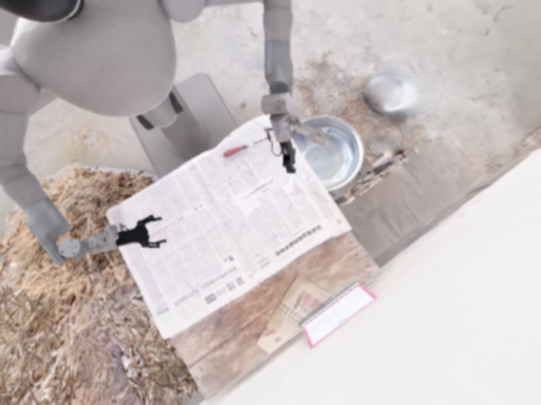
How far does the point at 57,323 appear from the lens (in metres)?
1.50

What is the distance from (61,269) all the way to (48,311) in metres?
0.28

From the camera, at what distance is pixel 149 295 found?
47.11 inches

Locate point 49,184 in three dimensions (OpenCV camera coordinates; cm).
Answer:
(-125.1, -10.4, 183.3)

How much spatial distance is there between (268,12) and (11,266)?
196.9 centimetres

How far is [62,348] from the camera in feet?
4.91

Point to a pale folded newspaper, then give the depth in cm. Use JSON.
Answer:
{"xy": [306, 296], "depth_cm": 115.4}

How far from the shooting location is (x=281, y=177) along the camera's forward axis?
1.24m

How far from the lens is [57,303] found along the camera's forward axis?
1549mm

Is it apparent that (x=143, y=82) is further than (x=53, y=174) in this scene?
No

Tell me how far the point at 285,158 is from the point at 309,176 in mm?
167

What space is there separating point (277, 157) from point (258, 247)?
351 millimetres

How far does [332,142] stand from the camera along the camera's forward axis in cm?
154.7

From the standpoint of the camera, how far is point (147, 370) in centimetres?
153.8

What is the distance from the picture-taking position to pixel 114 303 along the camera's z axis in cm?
167.4

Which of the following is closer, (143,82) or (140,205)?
(143,82)

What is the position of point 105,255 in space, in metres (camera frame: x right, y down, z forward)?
(-0.893, 0.288, 1.751)

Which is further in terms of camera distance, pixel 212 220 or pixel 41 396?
pixel 41 396
